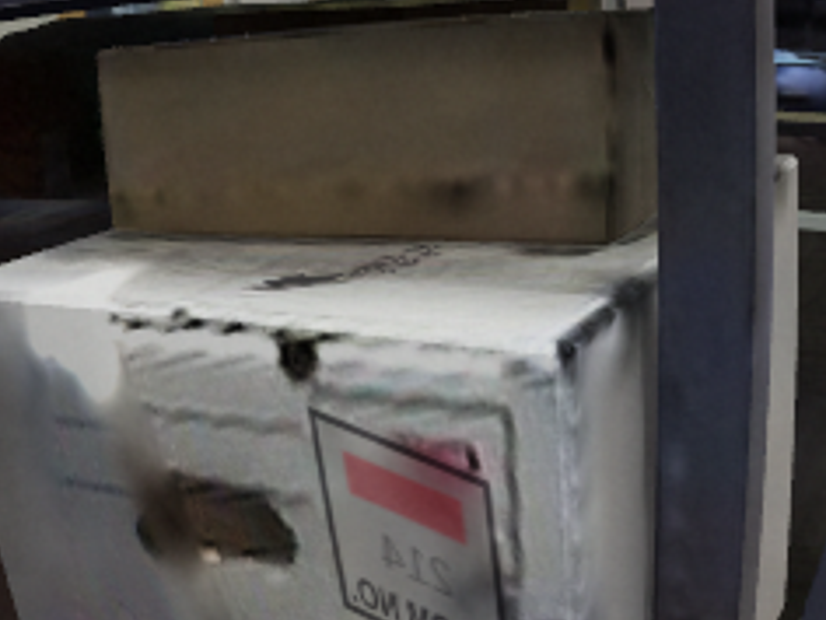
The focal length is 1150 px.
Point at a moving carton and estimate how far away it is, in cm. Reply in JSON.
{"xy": [432, 439], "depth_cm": 39.6}
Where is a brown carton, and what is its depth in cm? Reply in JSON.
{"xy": [302, 99], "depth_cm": 52.0}
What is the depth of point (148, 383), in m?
0.46
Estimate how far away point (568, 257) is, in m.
0.47
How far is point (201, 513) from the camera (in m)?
0.47
